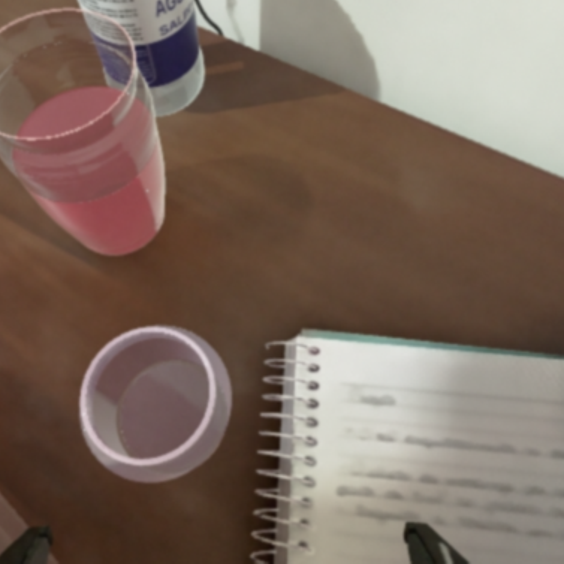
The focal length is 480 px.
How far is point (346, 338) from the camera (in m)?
0.235
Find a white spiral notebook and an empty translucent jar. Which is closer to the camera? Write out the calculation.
White spiral notebook: pixel (436, 460), depth ~ 20.7 cm
Empty translucent jar: pixel (127, 398), depth ~ 24.5 cm
Comparison: 20.7 < 24.5
Answer: white spiral notebook
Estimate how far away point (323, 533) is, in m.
0.197
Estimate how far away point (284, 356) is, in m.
0.251
